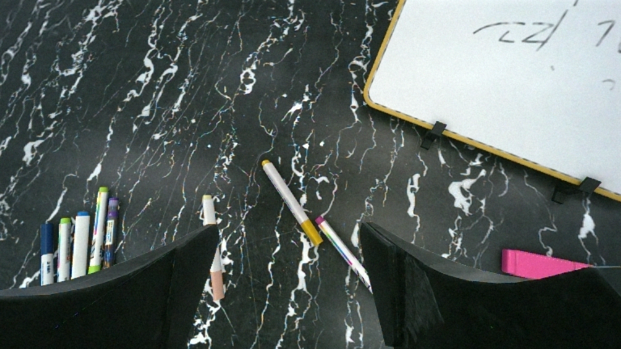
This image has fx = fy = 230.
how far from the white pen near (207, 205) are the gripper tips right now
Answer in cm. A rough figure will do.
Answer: 19 centimetres
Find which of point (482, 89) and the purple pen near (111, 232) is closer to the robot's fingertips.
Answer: point (482, 89)
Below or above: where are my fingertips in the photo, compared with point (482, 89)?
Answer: below
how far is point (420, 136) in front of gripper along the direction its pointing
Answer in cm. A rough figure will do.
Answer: 15 centimetres
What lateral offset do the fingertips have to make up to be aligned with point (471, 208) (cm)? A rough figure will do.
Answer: 20 centimetres to the right
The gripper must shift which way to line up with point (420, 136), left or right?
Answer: right
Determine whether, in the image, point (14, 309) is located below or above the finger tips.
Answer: below
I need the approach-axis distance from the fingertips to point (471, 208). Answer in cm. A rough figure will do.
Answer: 7 centimetres
